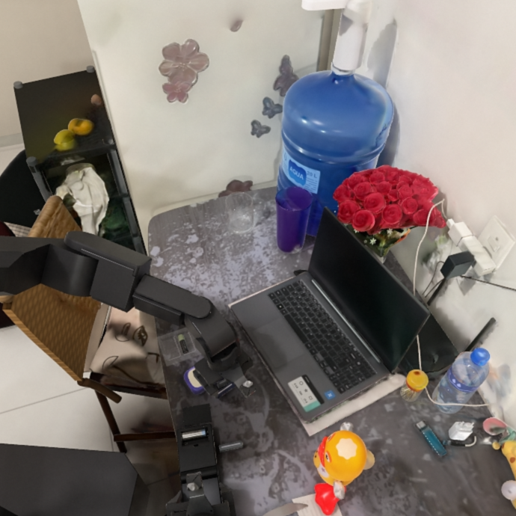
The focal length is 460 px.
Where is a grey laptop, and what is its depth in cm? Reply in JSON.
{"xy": [327, 370], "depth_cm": 105.9}
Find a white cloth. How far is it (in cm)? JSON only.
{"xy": [90, 191], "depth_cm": 172.5}
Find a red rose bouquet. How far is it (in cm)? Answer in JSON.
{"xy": [389, 191], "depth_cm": 97.3}
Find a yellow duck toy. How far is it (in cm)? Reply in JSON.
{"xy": [336, 449], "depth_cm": 77.3}
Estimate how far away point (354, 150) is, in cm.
109.3
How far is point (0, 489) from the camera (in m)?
1.404
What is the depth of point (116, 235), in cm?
199.0
